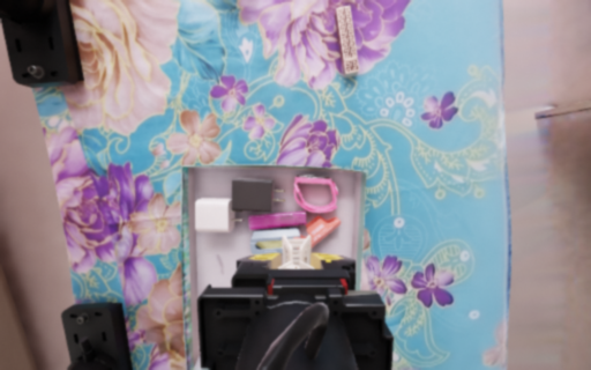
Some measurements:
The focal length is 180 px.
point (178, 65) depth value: 9.8 inches
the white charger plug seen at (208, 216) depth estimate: 9.3 inches
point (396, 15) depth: 9.4 inches
